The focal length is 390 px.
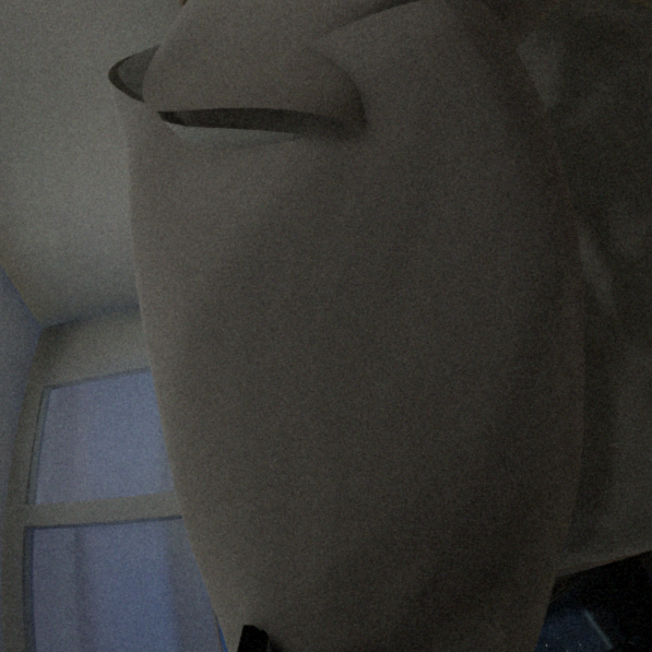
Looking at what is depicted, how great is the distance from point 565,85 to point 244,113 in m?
0.30

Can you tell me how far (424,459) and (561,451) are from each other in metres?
0.03

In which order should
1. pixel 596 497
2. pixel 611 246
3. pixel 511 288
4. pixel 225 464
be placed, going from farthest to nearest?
pixel 596 497, pixel 611 246, pixel 225 464, pixel 511 288

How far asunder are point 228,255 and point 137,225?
0.204 feet

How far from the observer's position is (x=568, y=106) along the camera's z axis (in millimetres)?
239

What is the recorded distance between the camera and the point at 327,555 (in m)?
0.07

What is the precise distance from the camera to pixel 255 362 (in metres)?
0.08

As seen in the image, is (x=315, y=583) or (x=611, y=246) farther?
(x=611, y=246)

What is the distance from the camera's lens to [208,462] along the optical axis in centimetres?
8.5

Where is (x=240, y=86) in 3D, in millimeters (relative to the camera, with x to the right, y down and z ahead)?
(-18, -53, 74)

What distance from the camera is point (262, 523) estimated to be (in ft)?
0.24

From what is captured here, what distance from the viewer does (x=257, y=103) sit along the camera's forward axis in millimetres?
68

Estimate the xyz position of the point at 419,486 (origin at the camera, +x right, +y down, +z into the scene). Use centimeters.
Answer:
(1.6, 2.7, 6.2)

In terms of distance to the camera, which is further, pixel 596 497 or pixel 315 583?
pixel 596 497

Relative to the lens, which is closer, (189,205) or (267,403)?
(267,403)

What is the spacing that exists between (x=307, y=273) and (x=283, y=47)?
5.9 cm

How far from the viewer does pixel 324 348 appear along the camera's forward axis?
0.07m

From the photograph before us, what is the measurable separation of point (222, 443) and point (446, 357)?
51 mm

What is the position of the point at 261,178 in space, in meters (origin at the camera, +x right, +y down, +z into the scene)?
(-0.013, -0.032, 0.079)

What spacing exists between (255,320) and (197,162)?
55mm

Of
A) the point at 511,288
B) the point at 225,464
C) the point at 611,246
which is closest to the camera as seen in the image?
the point at 511,288

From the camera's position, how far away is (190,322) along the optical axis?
9.1cm

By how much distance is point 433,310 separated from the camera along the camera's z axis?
0.205 feet
